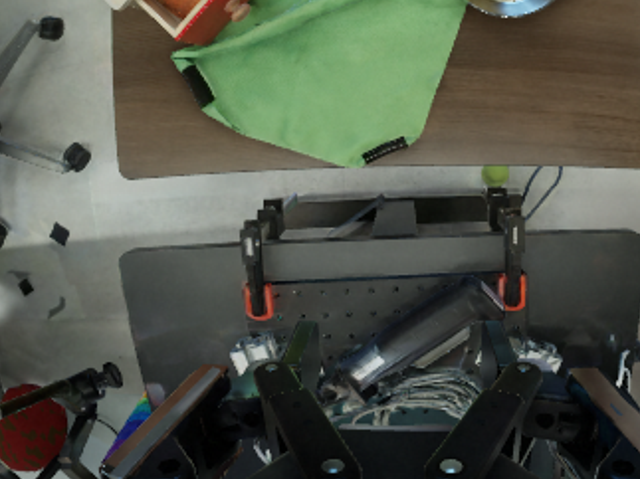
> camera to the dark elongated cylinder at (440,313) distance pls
20.3 in
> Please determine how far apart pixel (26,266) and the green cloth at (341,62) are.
52.2 in
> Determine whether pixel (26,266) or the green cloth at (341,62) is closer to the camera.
The green cloth at (341,62)
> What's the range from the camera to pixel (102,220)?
55.8 in
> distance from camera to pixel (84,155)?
52.3 in
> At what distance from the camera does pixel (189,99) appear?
23.6 in
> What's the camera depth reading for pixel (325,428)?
4.9 in
